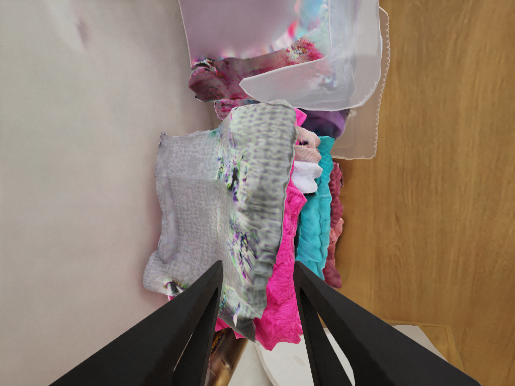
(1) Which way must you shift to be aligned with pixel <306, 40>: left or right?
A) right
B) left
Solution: A)
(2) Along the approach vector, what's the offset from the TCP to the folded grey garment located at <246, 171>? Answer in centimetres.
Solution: 2 cm
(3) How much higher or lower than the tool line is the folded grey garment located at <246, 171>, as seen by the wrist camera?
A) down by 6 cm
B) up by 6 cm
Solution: B)
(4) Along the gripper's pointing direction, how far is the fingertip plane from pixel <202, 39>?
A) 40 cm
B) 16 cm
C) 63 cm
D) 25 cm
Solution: B)
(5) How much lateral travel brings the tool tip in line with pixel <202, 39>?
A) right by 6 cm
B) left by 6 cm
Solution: B)
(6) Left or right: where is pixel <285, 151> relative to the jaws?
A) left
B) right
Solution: B)
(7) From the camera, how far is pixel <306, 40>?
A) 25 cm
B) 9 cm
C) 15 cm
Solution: C)
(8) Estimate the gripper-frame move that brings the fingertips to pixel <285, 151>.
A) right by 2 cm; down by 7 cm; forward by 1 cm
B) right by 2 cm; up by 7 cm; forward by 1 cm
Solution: B)
